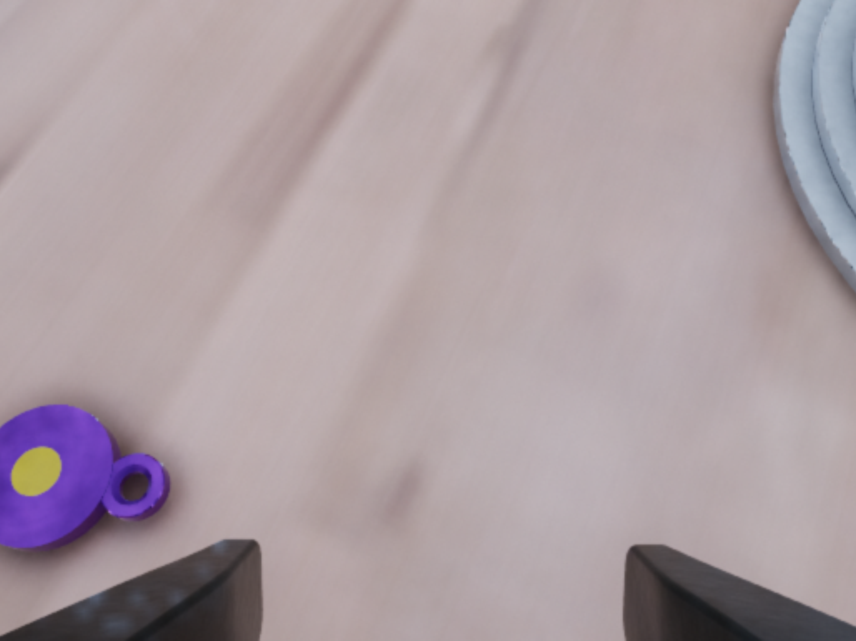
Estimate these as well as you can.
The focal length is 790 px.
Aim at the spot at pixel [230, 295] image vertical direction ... Up
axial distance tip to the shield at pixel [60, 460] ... 12 cm
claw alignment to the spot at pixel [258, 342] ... Left by 5 cm and up by 0 cm
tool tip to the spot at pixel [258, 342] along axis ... 14 cm
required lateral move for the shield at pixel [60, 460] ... Left
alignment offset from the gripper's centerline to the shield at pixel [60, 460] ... Left by 10 cm and down by 2 cm
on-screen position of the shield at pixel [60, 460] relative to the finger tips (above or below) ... Above
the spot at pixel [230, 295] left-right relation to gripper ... Left
